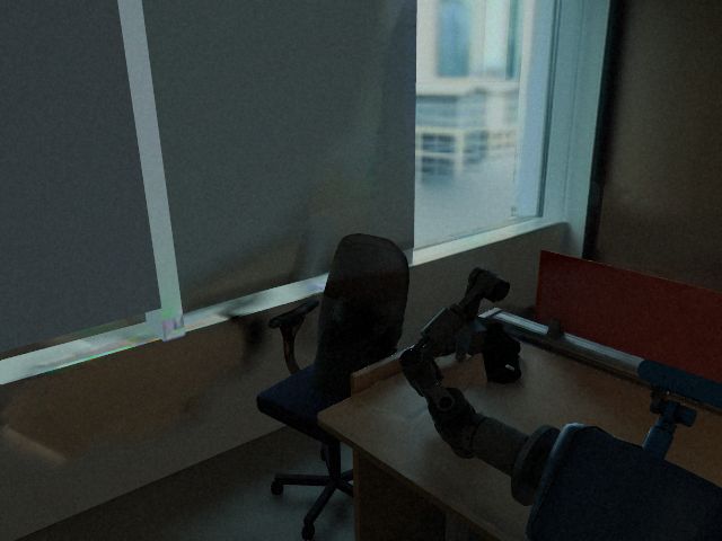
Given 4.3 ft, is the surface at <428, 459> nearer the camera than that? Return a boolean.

False

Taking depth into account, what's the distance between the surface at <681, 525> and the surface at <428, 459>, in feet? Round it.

3

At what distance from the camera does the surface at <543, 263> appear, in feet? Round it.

7

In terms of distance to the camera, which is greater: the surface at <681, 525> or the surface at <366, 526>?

surface at <366, 526>

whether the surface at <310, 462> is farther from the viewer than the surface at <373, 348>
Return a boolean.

True

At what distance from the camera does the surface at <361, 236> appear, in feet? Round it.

8

